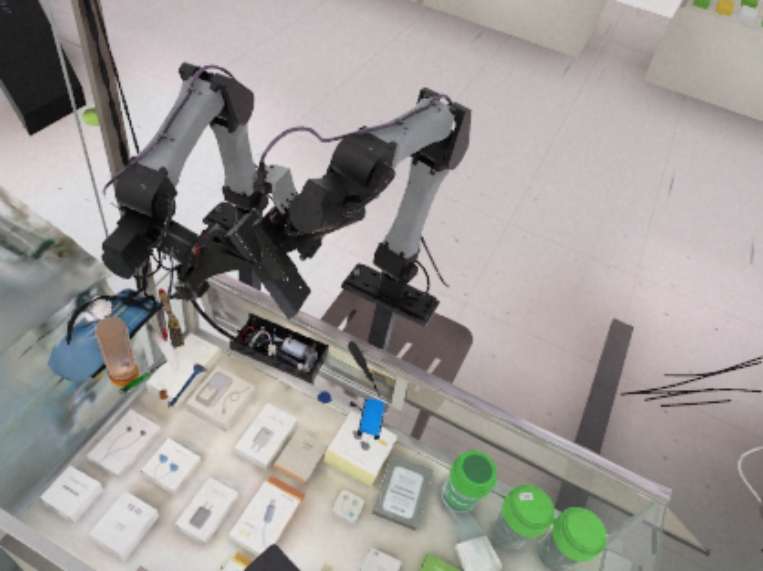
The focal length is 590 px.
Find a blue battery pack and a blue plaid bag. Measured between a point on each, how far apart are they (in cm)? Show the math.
Blue battery pack: pixel (375, 429), depth ≈ 109.0 cm
Blue plaid bag: pixel (84, 349), depth ≈ 109.6 cm
Difference across the image ≈ 55.7 cm
Depth difference = 109.6 − 109.0 = 0.6 cm
Total distance = √(difference across the image² + depth difference²) = √(55.7² + 0.6²) = 55.7 cm
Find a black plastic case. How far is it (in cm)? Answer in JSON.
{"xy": [274, 287], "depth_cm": 100.6}
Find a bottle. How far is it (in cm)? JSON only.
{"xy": [119, 362], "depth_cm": 105.2}
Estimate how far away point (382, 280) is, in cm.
127.5
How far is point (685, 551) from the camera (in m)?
1.819
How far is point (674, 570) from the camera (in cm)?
177.7
